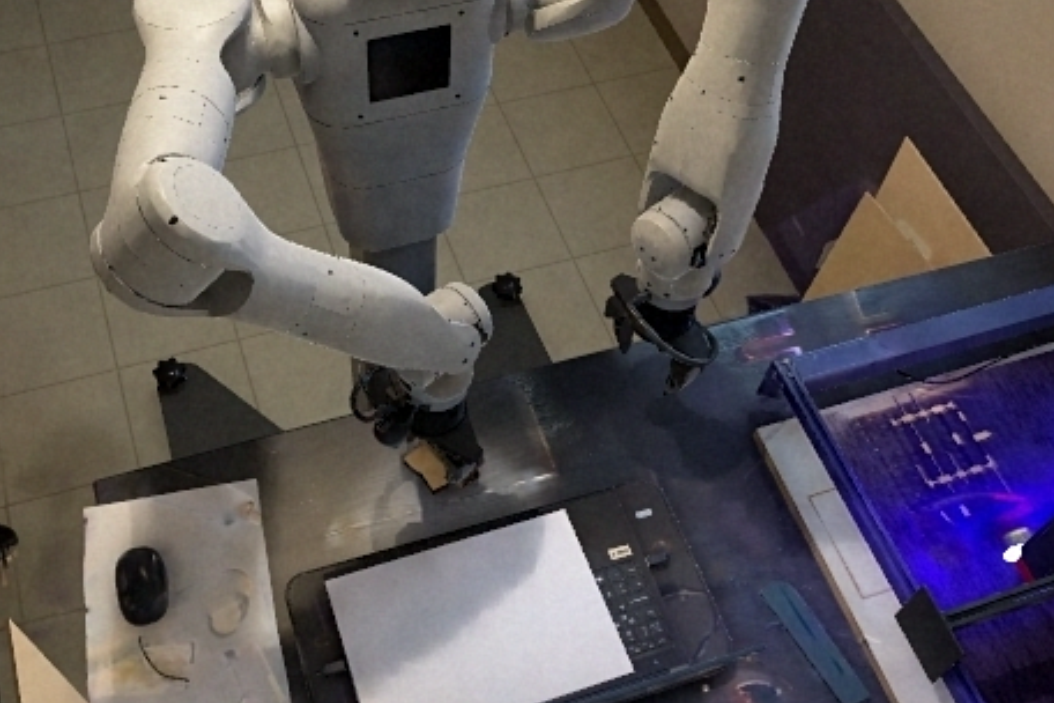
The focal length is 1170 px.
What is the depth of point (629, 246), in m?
2.64
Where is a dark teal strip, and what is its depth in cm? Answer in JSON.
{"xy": [844, 676], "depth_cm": 133.6}
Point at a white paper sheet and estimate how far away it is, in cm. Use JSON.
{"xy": [216, 528], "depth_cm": 140.1}
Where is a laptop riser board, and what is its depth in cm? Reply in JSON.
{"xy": [687, 602], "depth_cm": 135.8}
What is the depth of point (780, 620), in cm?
137.0
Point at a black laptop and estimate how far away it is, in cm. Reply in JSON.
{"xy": [611, 574], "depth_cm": 135.8}
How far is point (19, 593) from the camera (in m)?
2.15
